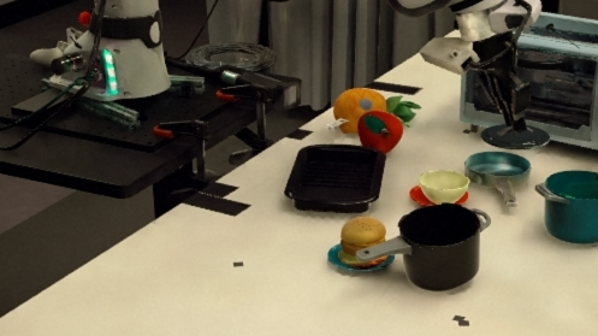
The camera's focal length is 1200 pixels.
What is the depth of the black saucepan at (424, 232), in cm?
180.7
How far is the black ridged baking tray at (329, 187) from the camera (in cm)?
200.4
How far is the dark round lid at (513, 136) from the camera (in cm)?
197.6
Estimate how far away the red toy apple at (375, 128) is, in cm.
216.5
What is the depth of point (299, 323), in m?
1.62
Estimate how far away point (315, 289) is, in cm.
170.8
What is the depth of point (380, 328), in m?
1.61
